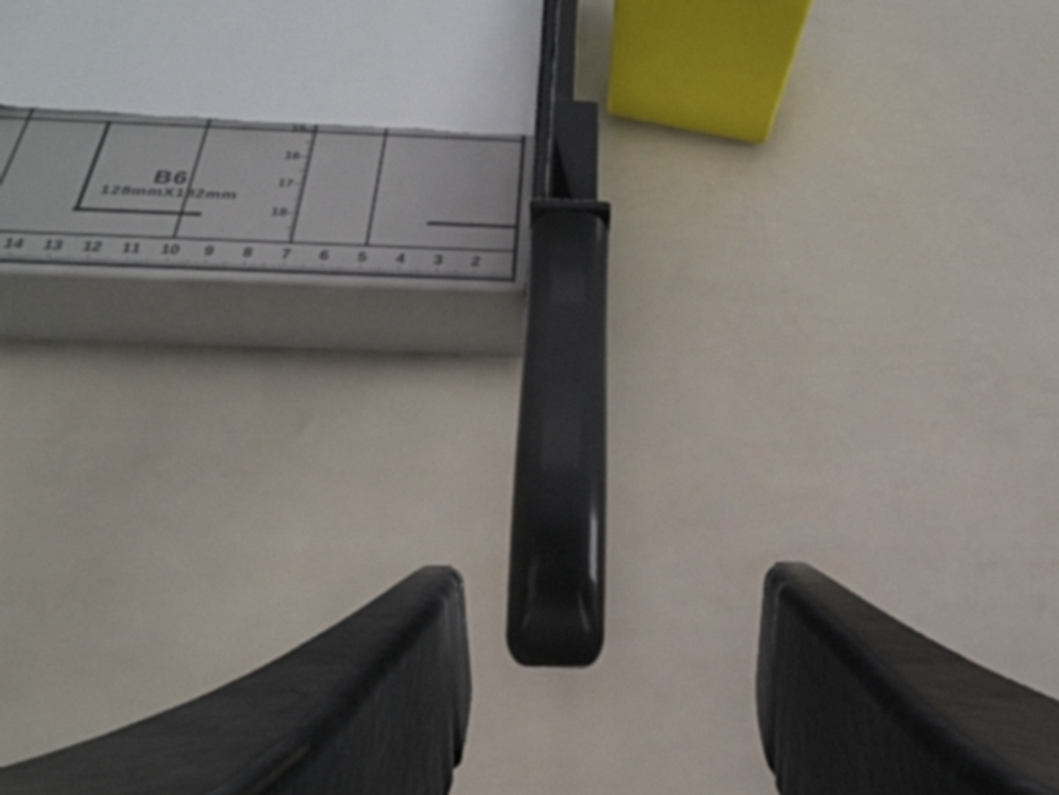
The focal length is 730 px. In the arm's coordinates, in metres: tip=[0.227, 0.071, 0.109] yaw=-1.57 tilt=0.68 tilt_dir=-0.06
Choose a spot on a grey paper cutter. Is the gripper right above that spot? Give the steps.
Grey paper cutter: at (140, 260)
Where the gripper would land: (592, 686)
Gap right in the picture ≈ -0.121 m
Gap up in the picture ≈ 0.103 m
Picture right, in the arm's axes = (cos(yaw), sin(yaw)) = (cos(-1.57), sin(-1.57)) = (0.001, -1.000)
Picture up, in the arm's axes = (-sin(yaw), cos(yaw)) = (1.000, 0.001)
Move = gap right × picture right + gap up × picture up = -0.121 × (0.001, -1.000) + 0.103 × (1.000, 0.001) = (0.103, 0.121) m
Goal = tip + move = (0.227, 0.071) + (0.103, 0.121) = (0.330, 0.192) m
Length of the move = √(0.103² + 0.121²) = 0.159 m
Lined up (within 0.02 m)? 0.159 ≥ 0.02, so no
